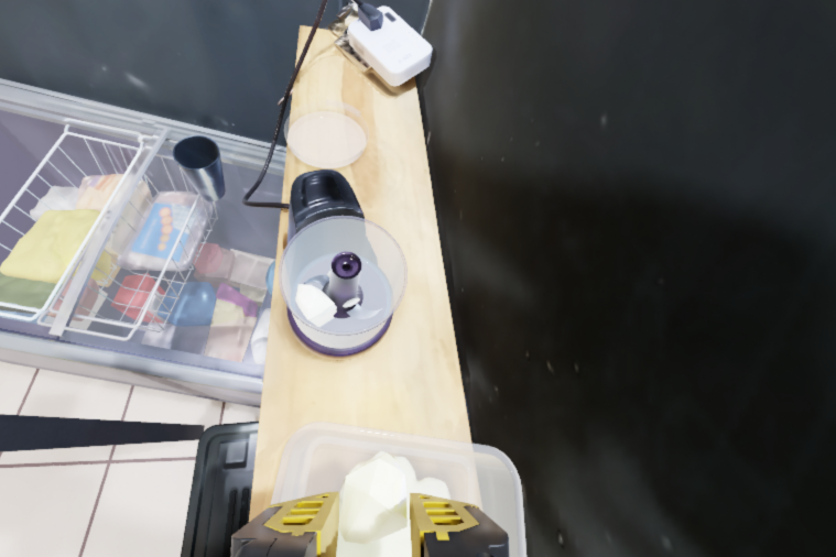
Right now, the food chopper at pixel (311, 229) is 0.20 meters from the gripper tips.
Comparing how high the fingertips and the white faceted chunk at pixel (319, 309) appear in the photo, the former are lower.
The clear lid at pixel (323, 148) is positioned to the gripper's left.
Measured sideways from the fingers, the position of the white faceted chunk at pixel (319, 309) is 0.05 meters to the left.
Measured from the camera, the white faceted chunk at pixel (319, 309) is 0.29 meters away.
